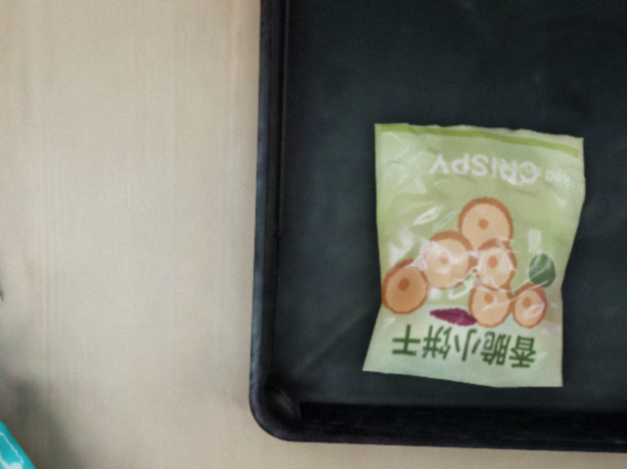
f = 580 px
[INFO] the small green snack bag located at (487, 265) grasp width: 3 inches.
